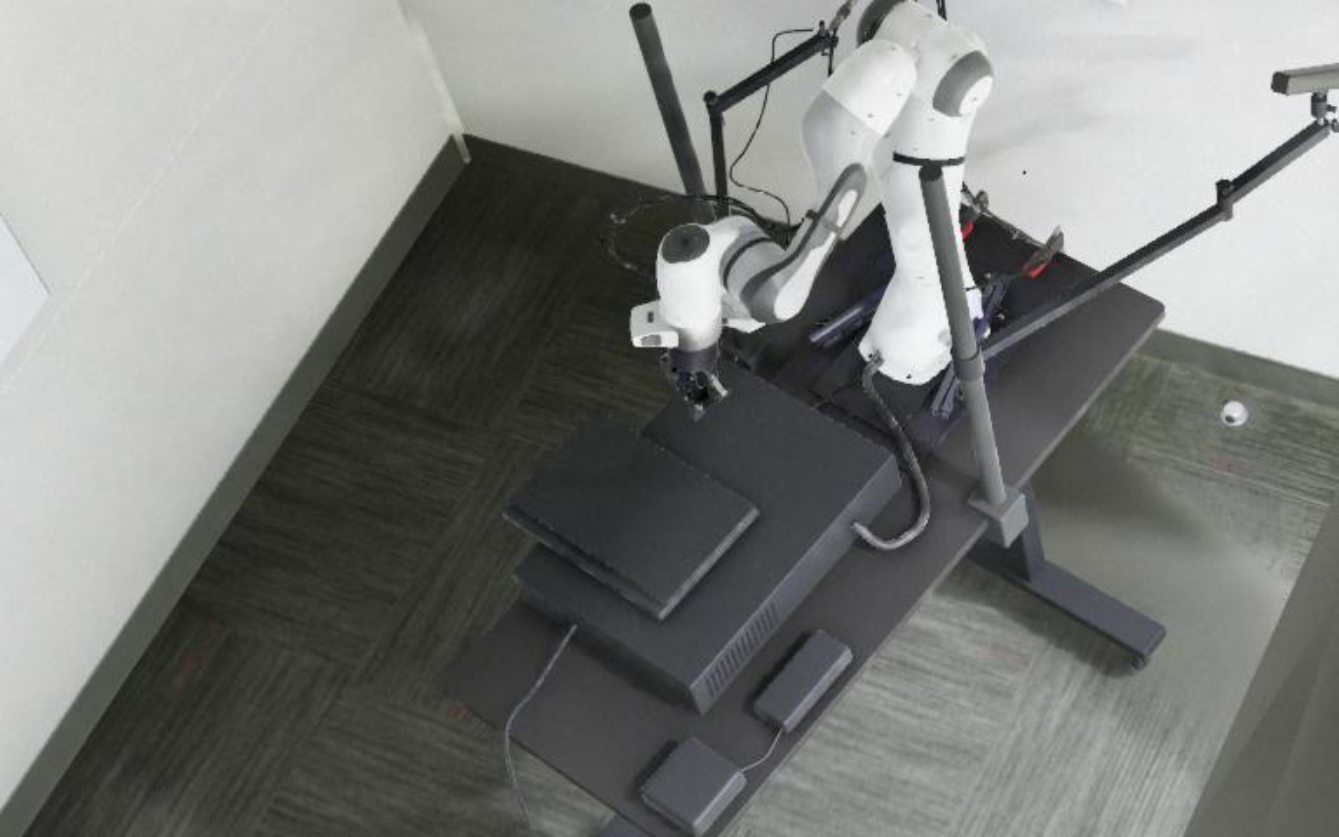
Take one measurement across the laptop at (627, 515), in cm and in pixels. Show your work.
True size ~ 23.5 cm
Endpoints: (589, 573), (669, 453)
Size in pixels = sqrt((669 - 589)**2 + (573 - 453)**2) = 144 px
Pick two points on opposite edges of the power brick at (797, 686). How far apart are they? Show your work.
True size ~ 16.0 cm
Endpoints: (768, 721), (836, 642)
Size in pixels = sqrt((836 - 768)**2 + (721 - 642)**2) = 104 px
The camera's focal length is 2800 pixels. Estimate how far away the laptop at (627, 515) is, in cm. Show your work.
Distance from the camera = focal length * true size / size in pixels = 2800 * 23.5 / 144 = 456.9 cm
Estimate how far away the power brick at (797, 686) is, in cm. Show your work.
Distance from the camera = focal length * true size / size in pixels = 2800 * 16.0 / 104 = 430.8 cm
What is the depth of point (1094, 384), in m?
4.433
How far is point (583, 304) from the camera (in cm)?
588.7
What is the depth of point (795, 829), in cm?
508.4
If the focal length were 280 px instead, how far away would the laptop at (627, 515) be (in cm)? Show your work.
Distance from the camera = focal length * true size / size in pixels = 280 * 23.5 / 144 = 45.7 cm
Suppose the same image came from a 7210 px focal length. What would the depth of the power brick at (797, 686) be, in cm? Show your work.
Distance from the camera = focal length * true size / size in pixels = 7210 * 16.0 / 104 = 1109.2 cm
